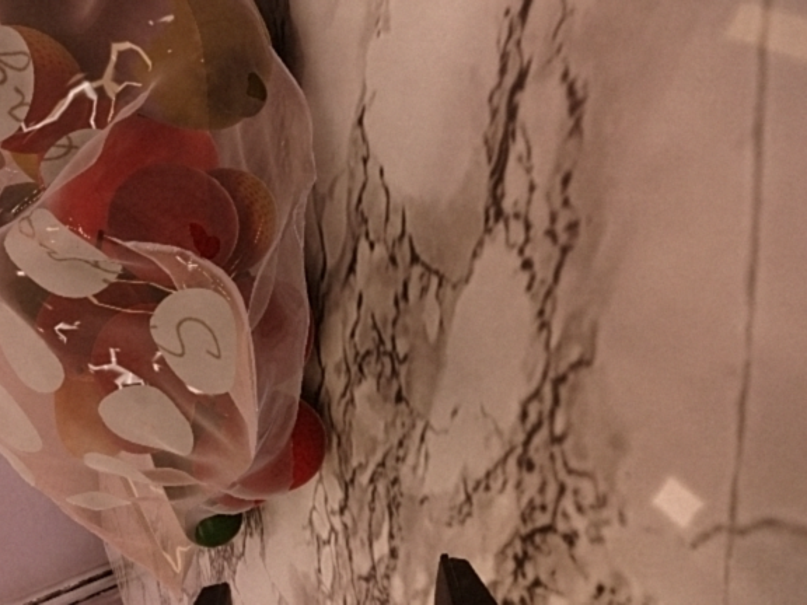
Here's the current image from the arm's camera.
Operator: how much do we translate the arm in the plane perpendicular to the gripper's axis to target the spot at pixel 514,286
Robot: right 4.3 cm / up 2.6 cm
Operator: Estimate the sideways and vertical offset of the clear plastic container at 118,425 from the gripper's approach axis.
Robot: left 5.6 cm / down 3.1 cm
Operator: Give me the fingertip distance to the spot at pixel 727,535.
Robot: 6.7 cm
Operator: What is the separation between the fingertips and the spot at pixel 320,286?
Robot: 11.5 cm
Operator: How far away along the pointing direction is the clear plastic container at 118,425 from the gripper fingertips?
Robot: 8.2 cm
